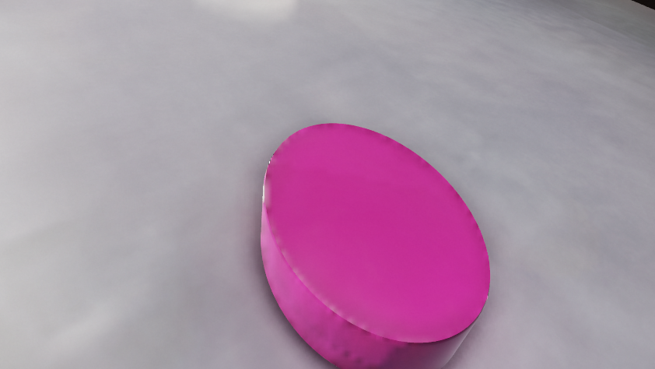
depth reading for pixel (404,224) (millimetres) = 79
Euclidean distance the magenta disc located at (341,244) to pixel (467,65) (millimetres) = 134
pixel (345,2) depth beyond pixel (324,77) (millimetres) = 59
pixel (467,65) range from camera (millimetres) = 176
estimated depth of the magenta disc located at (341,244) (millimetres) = 74
